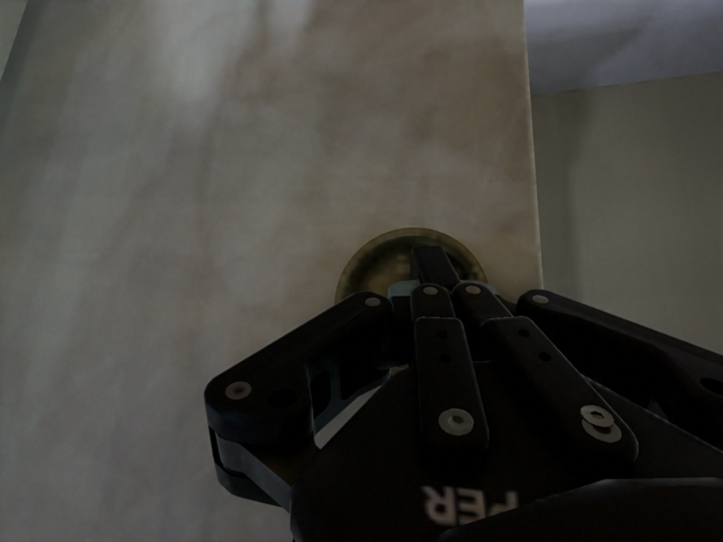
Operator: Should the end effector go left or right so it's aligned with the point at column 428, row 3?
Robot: right
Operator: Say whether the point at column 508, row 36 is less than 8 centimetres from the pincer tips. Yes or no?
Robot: no
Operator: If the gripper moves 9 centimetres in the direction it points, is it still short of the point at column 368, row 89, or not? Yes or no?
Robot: no
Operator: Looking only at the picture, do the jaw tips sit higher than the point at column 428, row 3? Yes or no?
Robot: no
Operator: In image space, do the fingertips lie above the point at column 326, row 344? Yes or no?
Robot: yes
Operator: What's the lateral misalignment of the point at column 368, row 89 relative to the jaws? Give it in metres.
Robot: 0.020 metres left
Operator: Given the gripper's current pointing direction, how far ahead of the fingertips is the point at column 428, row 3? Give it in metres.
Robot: 0.085 metres
